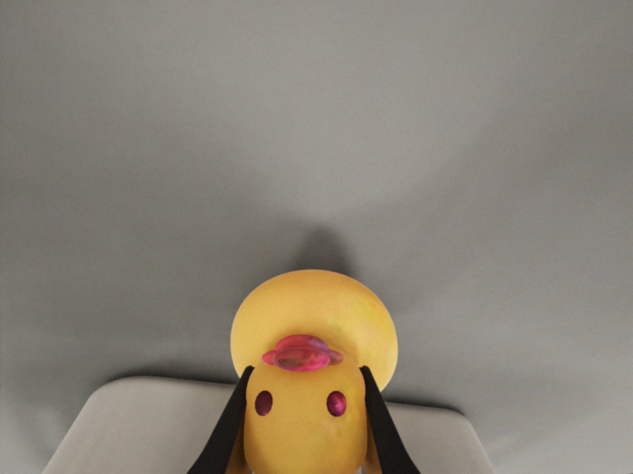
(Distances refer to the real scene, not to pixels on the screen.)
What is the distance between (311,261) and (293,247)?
11 mm

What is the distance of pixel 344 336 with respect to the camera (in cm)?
10.1

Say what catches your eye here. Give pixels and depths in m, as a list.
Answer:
- yellow rubber duck [322, 429]: 0.076 m

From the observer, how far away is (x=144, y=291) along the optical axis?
0.150 m

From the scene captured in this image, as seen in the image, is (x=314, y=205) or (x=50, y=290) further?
(x=50, y=290)

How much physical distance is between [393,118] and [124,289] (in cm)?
13.7

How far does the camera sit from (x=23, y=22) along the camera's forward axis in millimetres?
86

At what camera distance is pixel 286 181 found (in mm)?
118

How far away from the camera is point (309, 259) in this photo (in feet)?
0.466

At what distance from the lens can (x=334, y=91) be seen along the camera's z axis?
99 millimetres

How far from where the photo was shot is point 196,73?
95 mm

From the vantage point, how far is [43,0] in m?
0.083

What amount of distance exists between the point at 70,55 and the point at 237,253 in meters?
0.083

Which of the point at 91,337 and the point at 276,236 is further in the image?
the point at 91,337

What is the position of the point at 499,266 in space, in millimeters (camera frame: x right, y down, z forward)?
(84, 14, 149)

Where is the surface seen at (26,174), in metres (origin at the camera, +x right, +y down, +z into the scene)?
(-0.101, -0.022, 0.113)

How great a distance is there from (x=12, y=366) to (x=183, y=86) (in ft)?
0.654
